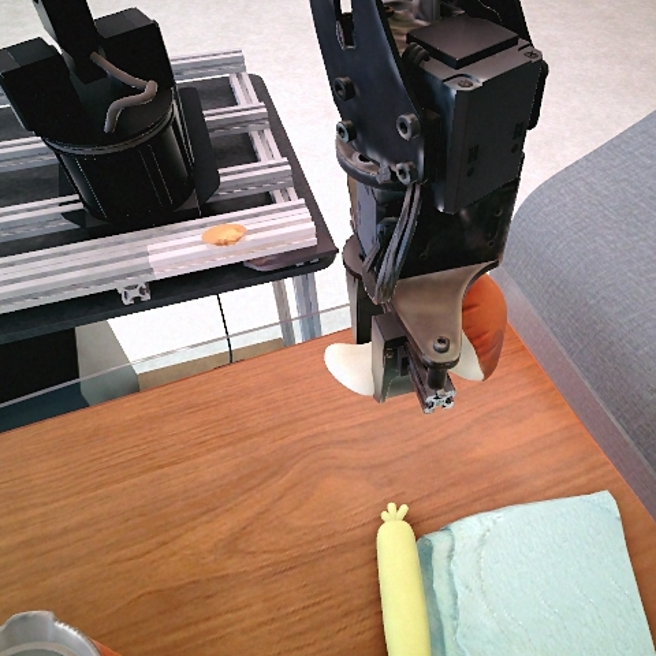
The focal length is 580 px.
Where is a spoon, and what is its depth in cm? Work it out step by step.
Pixel: (412, 637)
Edges: (380, 583), (422, 578)
Size in pixels = √((422 − 380)² + (583 − 578)²) = 42 px
Physical size ≈ 2.1 cm
Distance from the camera = focal length × physical size ÷ size in pixels = 580 × 2.1 ÷ 42 = 29.0 cm
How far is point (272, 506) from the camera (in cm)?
32.7
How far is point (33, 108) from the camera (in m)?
0.385
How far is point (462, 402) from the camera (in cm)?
37.6
